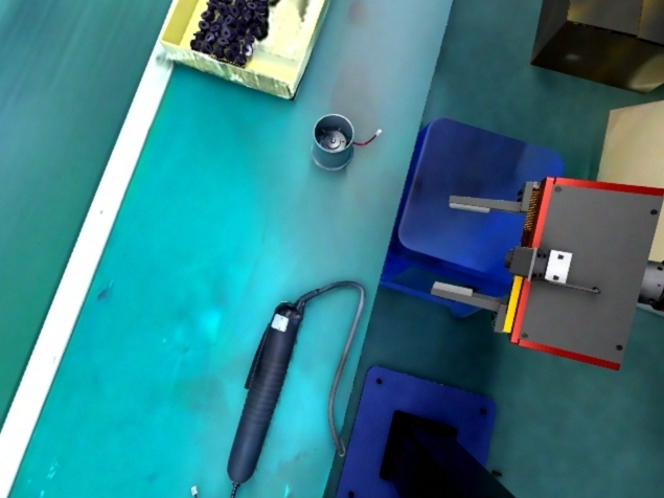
Prompt: In three-dimensional space, how far apart are the point at (x=402, y=306) and the black electric screwdriver located at (x=243, y=469)?
Response: 34.1 inches.

Prompt: In three-dimensional space, how far apart are the screwdriver cord located at (x=340, y=449) and the point at (x=120, y=287)?
Response: 13.6 inches.

Prompt: How far is it from the point at (x=613, y=442) over to the point at (x=269, y=361)?
Response: 51.1 inches.

Prompt: How far is the point at (x=210, y=354) from the point at (x=98, y=476)?
Response: 7.5 inches.

Prompt: Identify the one closer to the camera: the point at (x=613, y=442) or the screwdriver cord located at (x=340, y=449).
Response: The screwdriver cord located at (x=340, y=449).

Prompt: Please tell me the depth of the black electric screwdriver located at (x=243, y=469) as seen from the camera.
Response: 16.1 inches.

Prompt: How far is the point at (x=121, y=404) from me, looking through this camera?
Response: 17.8 inches.

Prompt: Checking: how far is the point at (x=402, y=306) from my camera right now?
Response: 47.6 inches.

